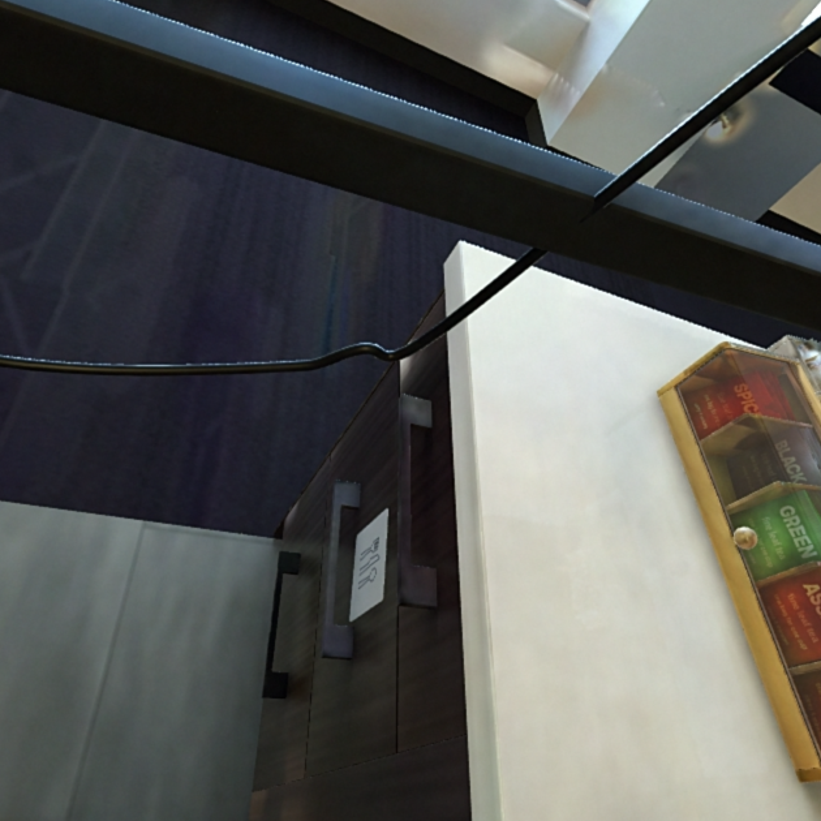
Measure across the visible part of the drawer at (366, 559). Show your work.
Physical size ≈ 44.2 cm
Endpoints: (350, 766), (381, 382)
Size in the image = √((381 - 350)² + (766 - 382)²) = 385 px
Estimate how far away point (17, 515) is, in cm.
110.3
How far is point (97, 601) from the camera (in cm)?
108.6
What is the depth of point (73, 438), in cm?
121.7
